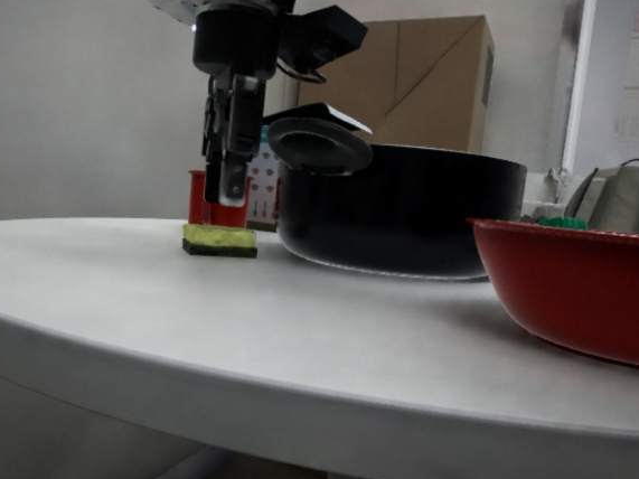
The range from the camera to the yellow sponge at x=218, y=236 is 17.4 inches.
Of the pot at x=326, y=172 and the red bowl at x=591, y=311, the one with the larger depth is the pot.
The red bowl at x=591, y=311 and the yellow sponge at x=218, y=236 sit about 12.2 inches from each other.
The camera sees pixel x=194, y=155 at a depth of 48.7 inches.
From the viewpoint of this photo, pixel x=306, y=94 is 59.2 inches away.
